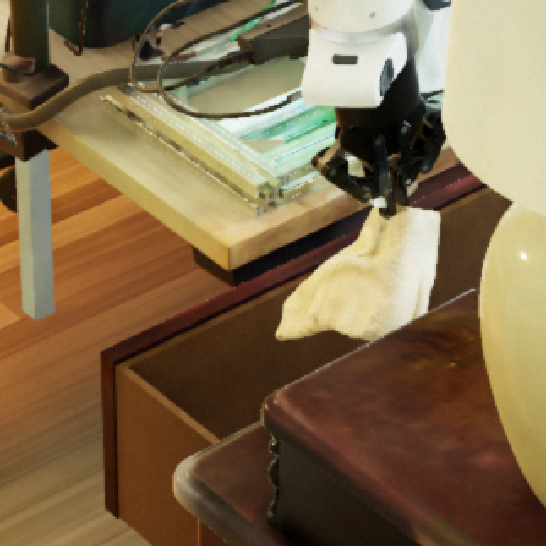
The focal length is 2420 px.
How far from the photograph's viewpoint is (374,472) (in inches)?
68.46

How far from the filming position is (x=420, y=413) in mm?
1793

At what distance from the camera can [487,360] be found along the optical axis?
1.637m

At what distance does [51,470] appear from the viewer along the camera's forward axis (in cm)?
322.9

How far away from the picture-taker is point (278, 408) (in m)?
1.800

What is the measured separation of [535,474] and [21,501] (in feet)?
5.299

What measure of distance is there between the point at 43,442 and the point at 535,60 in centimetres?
194.2

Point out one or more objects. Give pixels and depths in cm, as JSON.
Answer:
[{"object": "white cloth", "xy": [381, 298], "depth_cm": 204.2}]

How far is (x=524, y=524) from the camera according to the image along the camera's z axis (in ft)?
5.557

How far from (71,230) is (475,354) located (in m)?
1.894

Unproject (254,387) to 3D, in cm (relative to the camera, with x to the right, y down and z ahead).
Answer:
(-1.7, 10.6, 224.2)

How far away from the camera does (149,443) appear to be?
211.2cm

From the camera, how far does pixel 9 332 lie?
347.6 centimetres

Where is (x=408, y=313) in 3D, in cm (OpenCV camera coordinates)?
(11.4, 3.4, 204.7)
